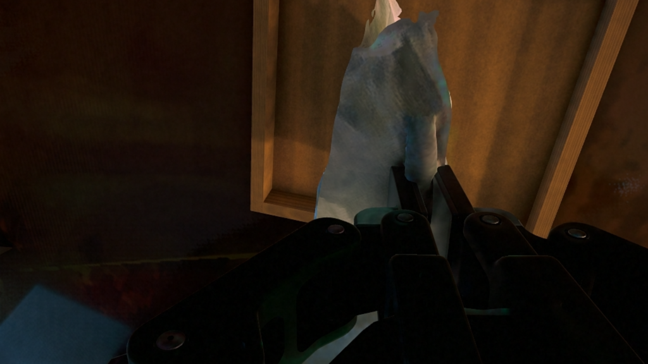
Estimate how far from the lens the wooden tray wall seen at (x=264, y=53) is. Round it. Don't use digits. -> Twenty-seven centimetres.
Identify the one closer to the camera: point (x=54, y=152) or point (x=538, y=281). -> Point (x=538, y=281).
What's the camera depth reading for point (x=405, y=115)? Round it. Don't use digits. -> Sixteen centimetres.
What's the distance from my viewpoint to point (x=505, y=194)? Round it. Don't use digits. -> Twenty-nine centimetres.
